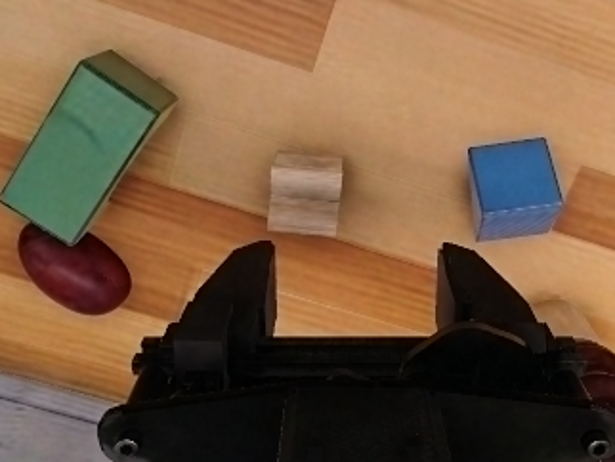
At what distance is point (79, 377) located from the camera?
11.28 inches

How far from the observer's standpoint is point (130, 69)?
0.222m

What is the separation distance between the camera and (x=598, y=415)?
12.0cm

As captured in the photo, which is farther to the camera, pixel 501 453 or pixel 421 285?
pixel 421 285

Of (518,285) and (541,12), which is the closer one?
(541,12)

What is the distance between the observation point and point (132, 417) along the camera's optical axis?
0.125 m

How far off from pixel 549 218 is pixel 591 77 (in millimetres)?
53

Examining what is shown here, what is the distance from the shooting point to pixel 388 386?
120 millimetres

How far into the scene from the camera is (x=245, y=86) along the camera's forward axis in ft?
0.756

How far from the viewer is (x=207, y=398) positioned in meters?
0.123

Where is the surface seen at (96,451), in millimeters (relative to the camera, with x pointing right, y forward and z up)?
(-85, 265, -88)

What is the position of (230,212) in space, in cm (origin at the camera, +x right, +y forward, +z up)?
(-3.0, 25.1, 0.7)

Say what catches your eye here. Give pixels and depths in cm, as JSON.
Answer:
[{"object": "green arch block", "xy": [128, 98], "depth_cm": 20.5}, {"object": "beige cross-shaped block", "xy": [312, 186], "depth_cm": 21.9}, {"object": "dark red egg", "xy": [62, 272], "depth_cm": 24.8}]

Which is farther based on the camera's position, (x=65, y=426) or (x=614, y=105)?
(x=65, y=426)

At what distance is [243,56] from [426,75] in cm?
6.6

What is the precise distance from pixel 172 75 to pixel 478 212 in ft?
0.402

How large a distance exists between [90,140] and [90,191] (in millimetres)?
18

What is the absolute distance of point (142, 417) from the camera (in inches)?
4.90
